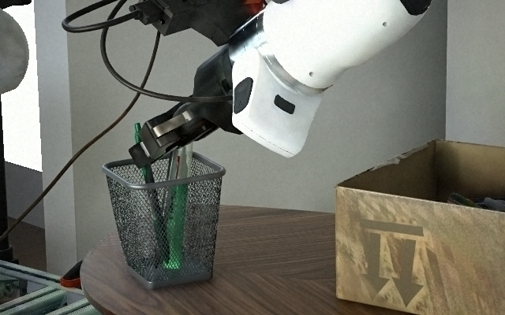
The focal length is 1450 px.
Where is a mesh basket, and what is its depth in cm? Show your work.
Location: (200, 270)
Endpoints: (116, 228), (219, 210)
Span in the image = sqrt((219 - 116)^2 + (228 - 210)^2) = 105 px
Physical span ≈ 10.5 cm
Depth = focal length * physical span / span in the image = 1450 * 10.5 / 105 = 145.0 cm
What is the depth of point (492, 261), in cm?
120.8
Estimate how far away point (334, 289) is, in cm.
134.7
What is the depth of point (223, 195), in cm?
312.2
